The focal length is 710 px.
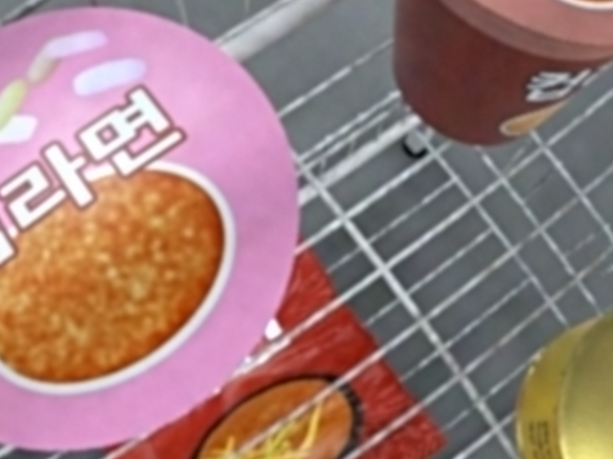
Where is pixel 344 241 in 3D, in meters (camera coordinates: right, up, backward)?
(0.032, -0.010, -0.594)

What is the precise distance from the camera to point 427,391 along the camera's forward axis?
564mm

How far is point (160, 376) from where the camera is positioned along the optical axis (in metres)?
0.135

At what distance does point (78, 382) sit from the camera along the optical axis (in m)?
0.134

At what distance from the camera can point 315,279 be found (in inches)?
19.30

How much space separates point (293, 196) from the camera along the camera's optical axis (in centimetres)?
14.8

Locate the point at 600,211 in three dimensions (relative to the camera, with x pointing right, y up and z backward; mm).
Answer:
(273, 20, -619)

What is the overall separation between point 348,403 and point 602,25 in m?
0.335

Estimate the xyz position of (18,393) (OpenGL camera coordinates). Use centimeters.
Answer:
(-5.8, -3.3, -13.2)

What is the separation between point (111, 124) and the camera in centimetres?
14.9

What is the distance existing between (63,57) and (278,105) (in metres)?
0.478

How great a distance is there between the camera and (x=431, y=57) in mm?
224

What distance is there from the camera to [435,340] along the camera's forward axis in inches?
9.89

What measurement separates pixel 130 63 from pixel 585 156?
568mm

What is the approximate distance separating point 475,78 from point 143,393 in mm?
143

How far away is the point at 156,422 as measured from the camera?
0.133 m
